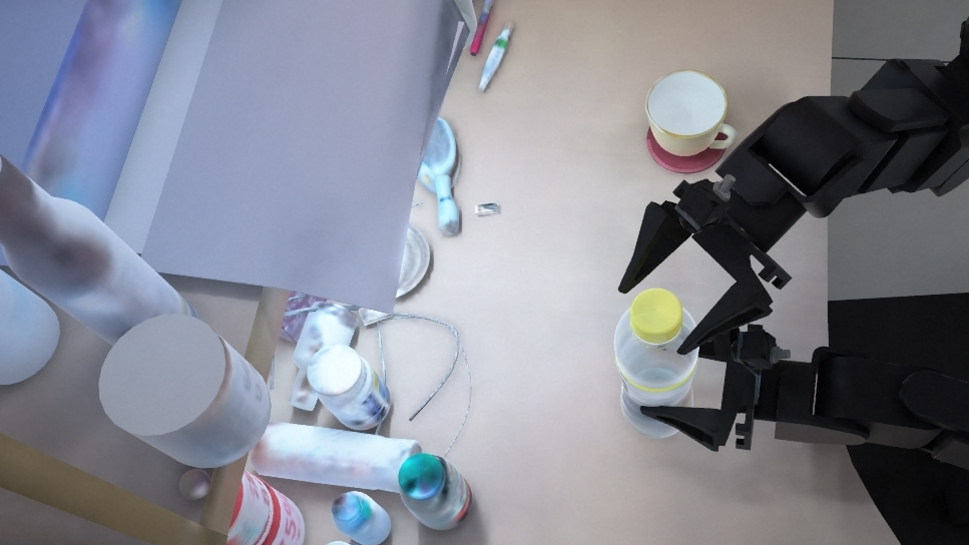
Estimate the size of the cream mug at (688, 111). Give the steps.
Real size ≈ 9.5 cm
Edge pixels: (677, 70), (699, 152)
Apparent size = √((699 - 677)² + (152 - 70)²) = 85 px
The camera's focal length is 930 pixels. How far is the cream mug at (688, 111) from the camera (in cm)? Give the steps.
Distance = focal length · real size / apparent size = 930 · 9.5 / 85 = 103.9 cm
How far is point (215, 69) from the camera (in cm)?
58.7
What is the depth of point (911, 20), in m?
2.027
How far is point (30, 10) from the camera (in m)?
0.521
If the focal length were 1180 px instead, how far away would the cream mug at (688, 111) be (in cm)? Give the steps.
Distance = focal length · real size / apparent size = 1180 · 9.5 / 85 = 131.9 cm
